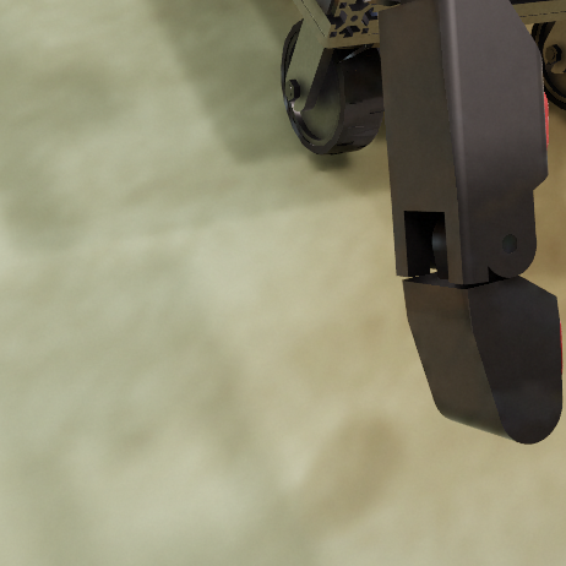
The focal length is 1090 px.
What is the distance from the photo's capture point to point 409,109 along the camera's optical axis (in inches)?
13.61

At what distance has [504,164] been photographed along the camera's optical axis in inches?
13.18

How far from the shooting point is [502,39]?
1.087ft

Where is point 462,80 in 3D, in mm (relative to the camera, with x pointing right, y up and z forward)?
(54, 61, 326)

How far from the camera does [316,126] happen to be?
1081 millimetres

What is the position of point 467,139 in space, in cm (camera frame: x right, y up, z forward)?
(5.6, 4.4, 32.8)

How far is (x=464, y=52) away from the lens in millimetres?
326

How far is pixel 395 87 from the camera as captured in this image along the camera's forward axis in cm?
35.1

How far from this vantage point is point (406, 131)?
1.147ft

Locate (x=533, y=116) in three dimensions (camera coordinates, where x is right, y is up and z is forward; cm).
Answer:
(7.9, 5.2, 33.8)

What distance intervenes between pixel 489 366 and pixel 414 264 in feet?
0.144

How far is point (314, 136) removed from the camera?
1.092 metres

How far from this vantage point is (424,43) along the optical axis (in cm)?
33.2
